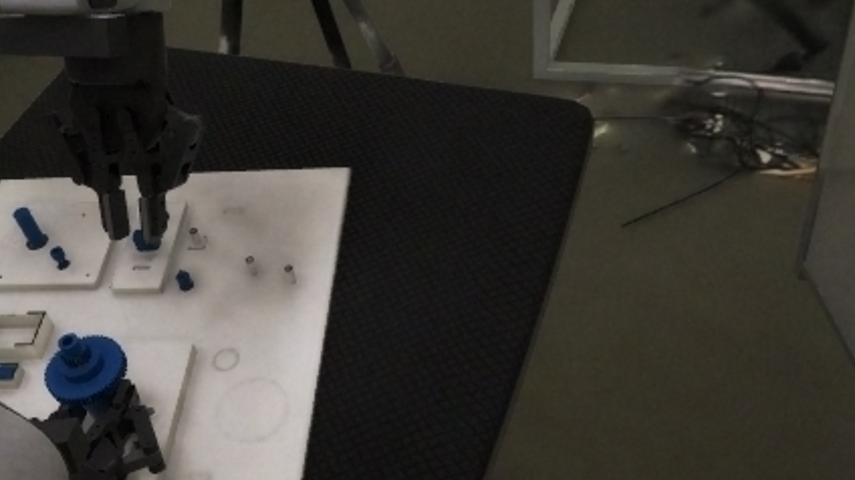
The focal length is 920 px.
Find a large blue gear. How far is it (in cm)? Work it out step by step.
Pixel: (63, 384)
Edge pixels: (50, 391), (122, 352)
Span in pixels = sqrt((122 - 50)**2 + (391 - 352)**2) = 82 px
Actual span ~ 6.0 cm
Depth = focal length * actual span / span in pixels = 920 * 6.0 / 82 = 67.3 cm
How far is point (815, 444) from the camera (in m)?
1.508
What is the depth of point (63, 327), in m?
0.851
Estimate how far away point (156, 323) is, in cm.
83.9
